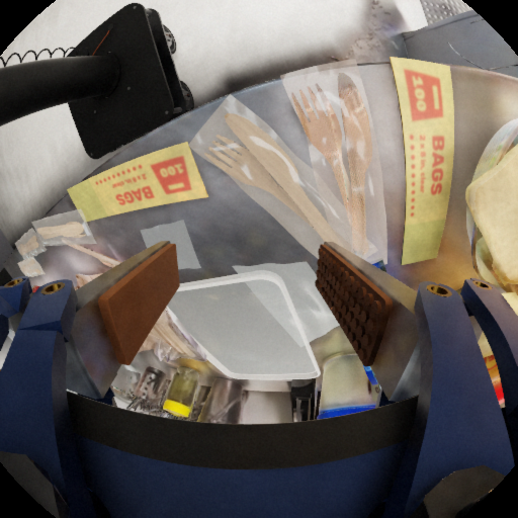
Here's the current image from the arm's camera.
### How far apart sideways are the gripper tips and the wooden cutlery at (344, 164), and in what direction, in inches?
2.8 inches right

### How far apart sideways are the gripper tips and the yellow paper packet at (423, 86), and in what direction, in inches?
5.0 inches right

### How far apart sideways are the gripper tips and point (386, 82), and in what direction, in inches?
3.9 inches right

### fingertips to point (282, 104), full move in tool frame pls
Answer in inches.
1.0 inches right, then 3.8 inches up, then 2.6 inches forward

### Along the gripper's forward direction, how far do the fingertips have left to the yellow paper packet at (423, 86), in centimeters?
Approximately 3.1 centimeters

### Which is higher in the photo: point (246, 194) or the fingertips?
Point (246, 194)

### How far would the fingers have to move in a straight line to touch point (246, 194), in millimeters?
Approximately 104 millimeters

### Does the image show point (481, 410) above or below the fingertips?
Below

